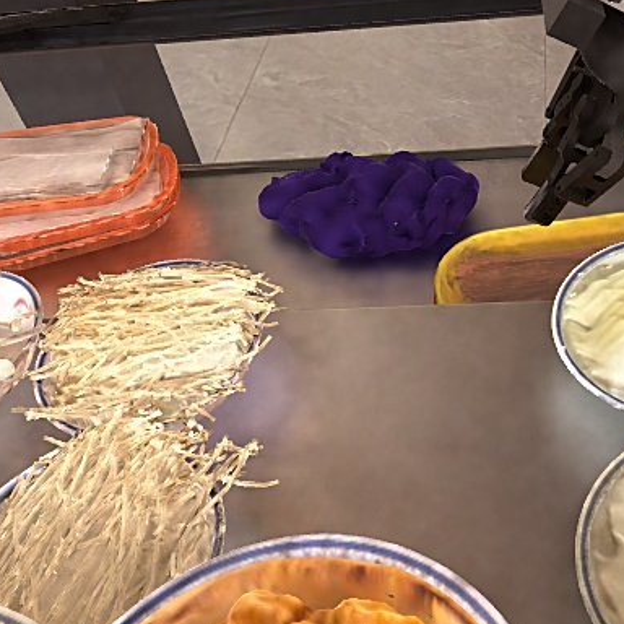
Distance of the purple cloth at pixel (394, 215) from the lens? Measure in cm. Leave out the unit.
70.5
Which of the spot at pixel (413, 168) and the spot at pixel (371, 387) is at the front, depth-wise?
spot at pixel (371, 387)
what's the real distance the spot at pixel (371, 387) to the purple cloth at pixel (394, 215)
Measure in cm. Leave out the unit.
23.6
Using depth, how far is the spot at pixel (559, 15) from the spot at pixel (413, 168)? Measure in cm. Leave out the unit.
29.1
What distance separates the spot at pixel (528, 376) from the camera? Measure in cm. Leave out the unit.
48.7
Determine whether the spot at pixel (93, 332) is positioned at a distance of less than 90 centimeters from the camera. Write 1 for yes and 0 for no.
1
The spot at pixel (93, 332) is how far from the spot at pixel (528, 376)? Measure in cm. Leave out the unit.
26.1
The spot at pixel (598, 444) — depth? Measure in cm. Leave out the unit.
44.5
